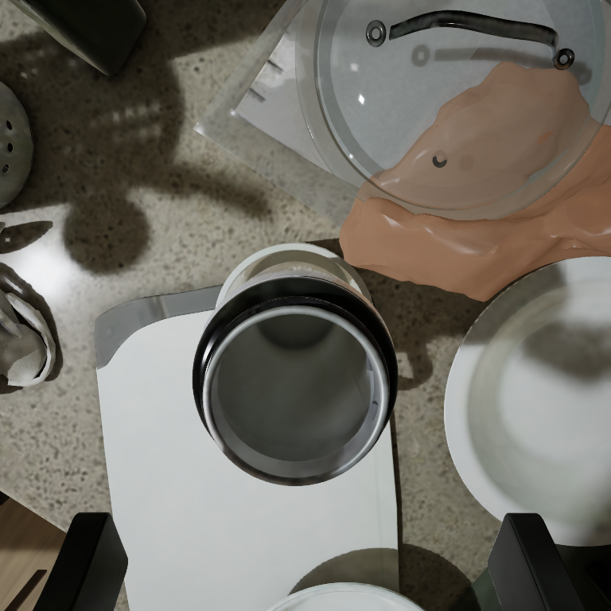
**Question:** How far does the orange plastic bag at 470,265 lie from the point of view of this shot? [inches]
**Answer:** around 10.7 in

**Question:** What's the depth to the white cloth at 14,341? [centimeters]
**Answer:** around 35.3 cm

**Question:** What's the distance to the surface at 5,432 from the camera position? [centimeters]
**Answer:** around 38.1 cm

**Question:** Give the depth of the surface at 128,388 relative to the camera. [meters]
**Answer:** around 0.367 m

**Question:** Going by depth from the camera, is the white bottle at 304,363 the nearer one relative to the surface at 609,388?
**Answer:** yes

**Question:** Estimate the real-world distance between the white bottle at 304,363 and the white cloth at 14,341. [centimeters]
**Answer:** around 23.7 cm

